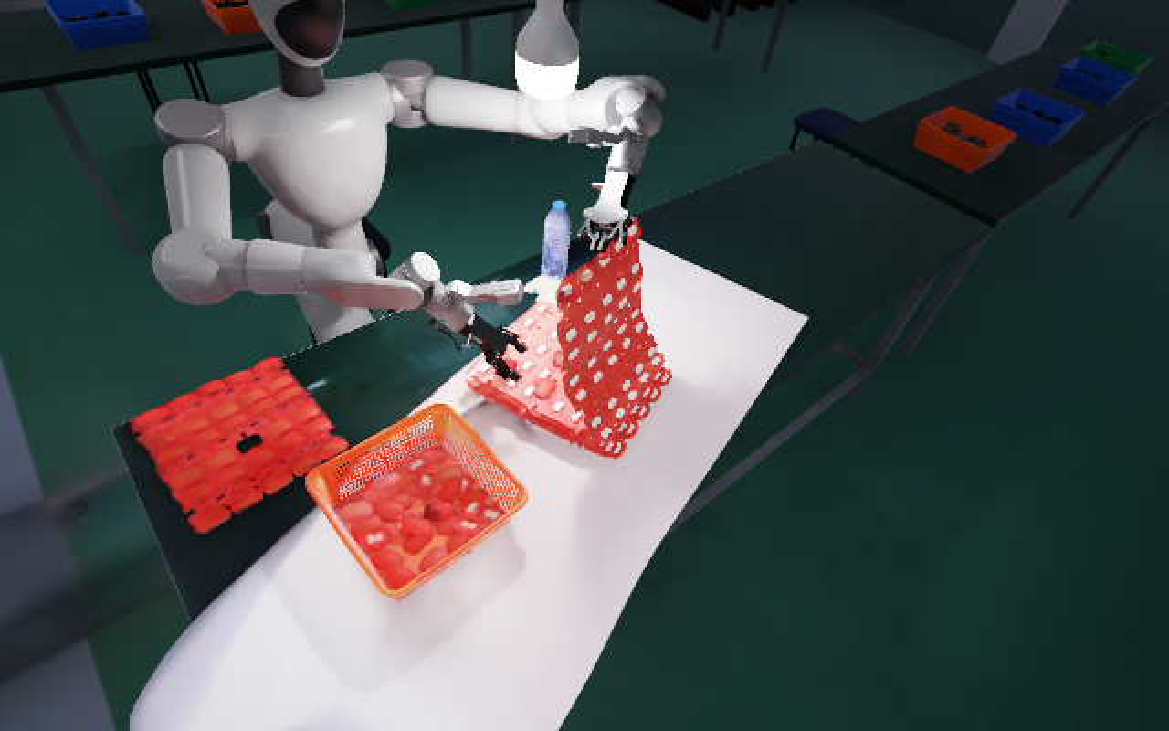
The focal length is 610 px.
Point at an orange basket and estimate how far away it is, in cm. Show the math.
Position in the image: (322, 488)
Opposite edges: (345, 544), (483, 441)
Apparent span = √((483 − 345)² + (544 − 441)²) = 172 px
Real span ≈ 28.7 cm
Distance = focal length × real span / apparent span = 610 × 28.7 / 172 = 101.8 cm
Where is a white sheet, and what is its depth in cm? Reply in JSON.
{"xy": [539, 603], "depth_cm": 101.8}
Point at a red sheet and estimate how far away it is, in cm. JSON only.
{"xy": [201, 492], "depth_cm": 111.1}
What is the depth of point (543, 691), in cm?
92.7
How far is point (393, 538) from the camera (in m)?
1.066
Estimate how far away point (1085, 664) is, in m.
1.867
